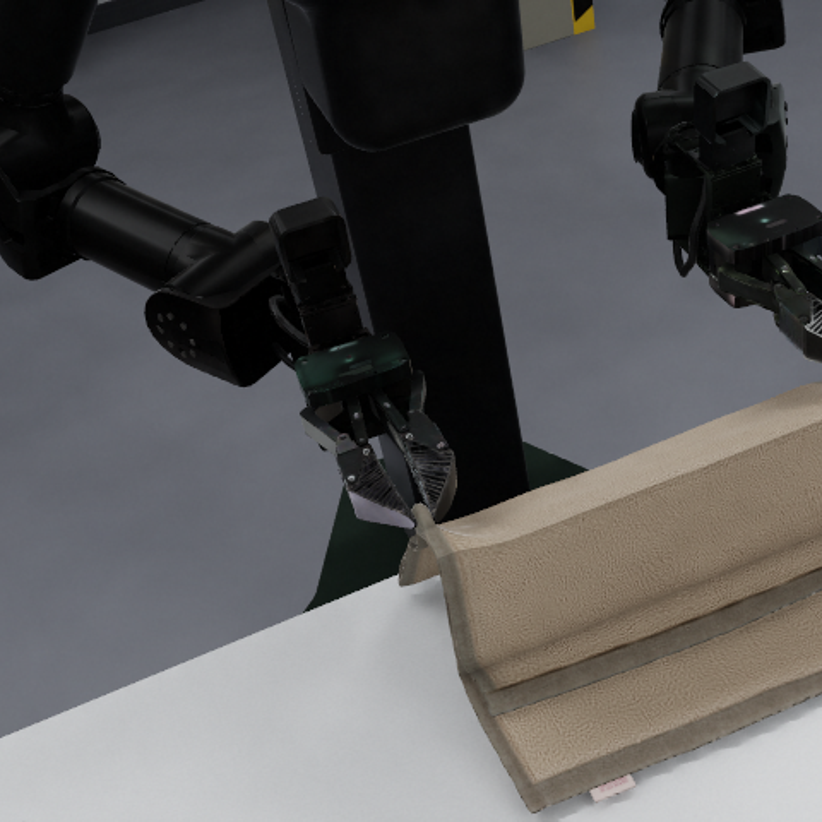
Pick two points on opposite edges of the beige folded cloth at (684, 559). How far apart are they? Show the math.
True span ≈ 19.4 cm
Opposite edges: (644, 448), (745, 727)
Apparent span = √((745 − 644)² + (727 − 448)²) = 297 px
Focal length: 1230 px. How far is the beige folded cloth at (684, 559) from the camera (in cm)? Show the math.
Distance from the camera = focal length × true span / apparent span = 1230 × 19.4 / 297 = 80.3 cm
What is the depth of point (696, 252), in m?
0.984
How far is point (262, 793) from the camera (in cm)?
82.3
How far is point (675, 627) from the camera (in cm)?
82.0
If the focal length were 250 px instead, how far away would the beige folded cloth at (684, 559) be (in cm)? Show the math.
Distance from the camera = focal length × true span / apparent span = 250 × 19.4 / 297 = 16.3 cm
